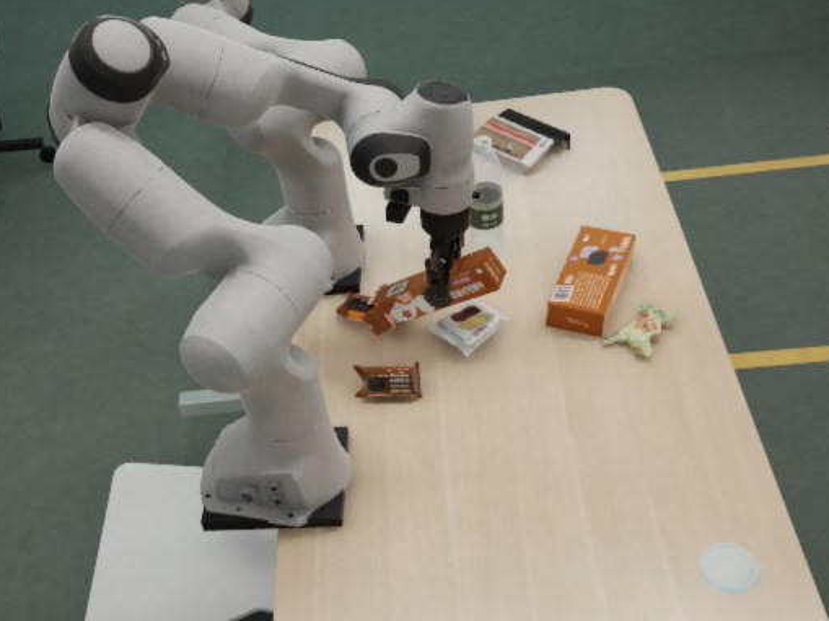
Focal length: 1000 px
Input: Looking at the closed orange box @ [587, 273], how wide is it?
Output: 0.10 m
